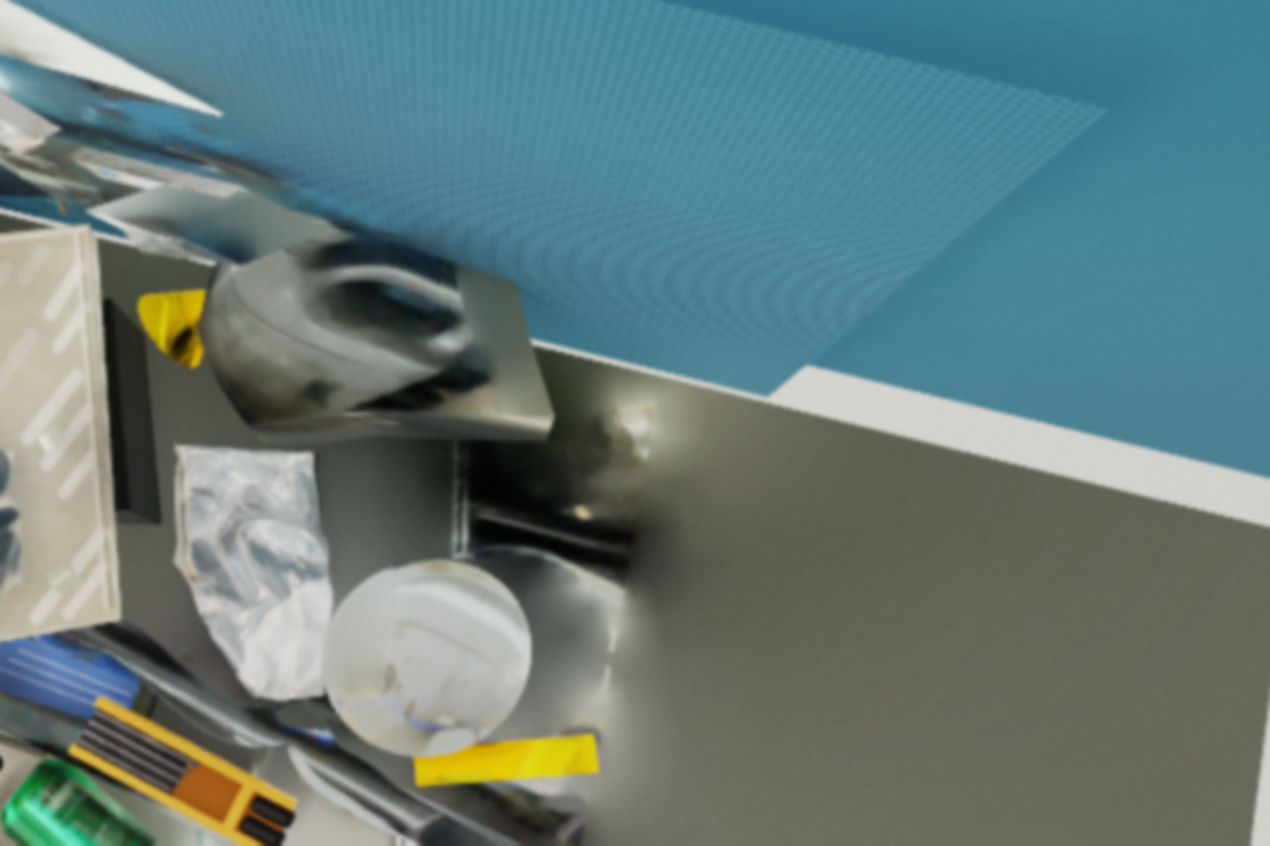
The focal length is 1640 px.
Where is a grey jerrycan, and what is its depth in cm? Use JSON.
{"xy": [399, 320], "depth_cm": 105.6}
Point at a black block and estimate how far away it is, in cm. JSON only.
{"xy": [131, 350], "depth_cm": 115.9}
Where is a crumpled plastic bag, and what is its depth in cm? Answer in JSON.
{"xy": [255, 551], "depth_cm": 117.2}
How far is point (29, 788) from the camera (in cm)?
109.4
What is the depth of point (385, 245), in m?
1.041
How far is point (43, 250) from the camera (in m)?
1.070
